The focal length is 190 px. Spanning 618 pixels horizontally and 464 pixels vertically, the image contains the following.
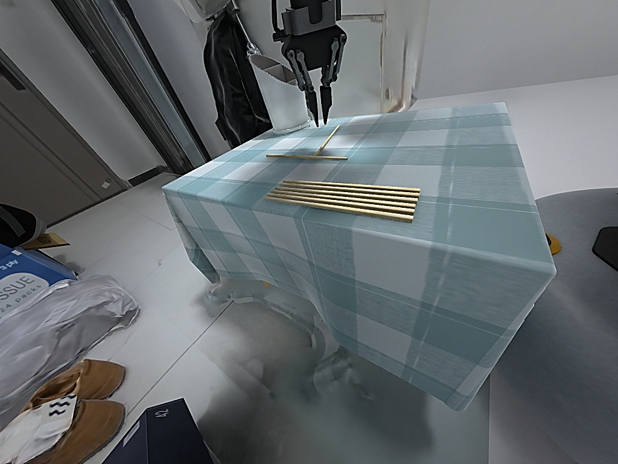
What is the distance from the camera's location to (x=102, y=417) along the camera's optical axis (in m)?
0.461

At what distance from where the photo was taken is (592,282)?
0.892ft

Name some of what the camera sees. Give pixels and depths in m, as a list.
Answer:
- white utensil holder (283, 99): 0.499 m
- wooden chopstick (322, 196): 0.252 m

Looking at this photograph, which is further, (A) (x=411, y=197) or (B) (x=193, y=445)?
(B) (x=193, y=445)

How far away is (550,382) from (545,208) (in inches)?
12.45

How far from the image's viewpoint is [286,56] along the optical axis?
271 millimetres

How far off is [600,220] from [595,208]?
42 mm

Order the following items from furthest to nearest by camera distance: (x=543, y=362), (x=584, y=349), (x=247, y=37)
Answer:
(x=247, y=37)
(x=543, y=362)
(x=584, y=349)

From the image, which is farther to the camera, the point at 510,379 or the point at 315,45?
the point at 510,379

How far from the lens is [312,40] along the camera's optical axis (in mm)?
266

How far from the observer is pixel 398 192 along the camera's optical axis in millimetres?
224

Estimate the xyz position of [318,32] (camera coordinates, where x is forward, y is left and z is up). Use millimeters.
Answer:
(260, -13, 270)

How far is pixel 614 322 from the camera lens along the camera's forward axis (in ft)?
0.777

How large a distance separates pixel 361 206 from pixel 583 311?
331mm

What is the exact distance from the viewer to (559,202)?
0.394 m

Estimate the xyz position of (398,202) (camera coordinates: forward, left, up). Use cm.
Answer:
(21.7, -10.1, 3.4)

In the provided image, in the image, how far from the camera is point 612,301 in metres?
0.251

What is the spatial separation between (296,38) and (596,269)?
1.778ft
